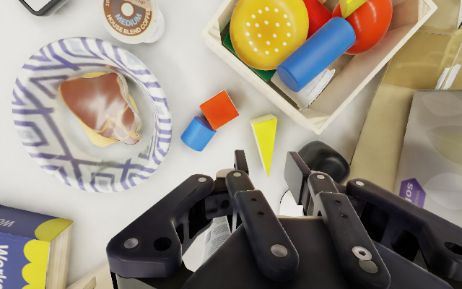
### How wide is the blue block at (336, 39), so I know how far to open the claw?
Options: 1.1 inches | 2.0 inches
1.1 inches

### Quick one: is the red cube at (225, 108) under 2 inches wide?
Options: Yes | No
Yes

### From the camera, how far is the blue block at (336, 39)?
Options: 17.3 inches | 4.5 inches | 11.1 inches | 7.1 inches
7.1 inches

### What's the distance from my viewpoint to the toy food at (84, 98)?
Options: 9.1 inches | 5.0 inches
9.1 inches

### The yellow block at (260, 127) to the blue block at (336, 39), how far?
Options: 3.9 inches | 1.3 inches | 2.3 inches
3.9 inches

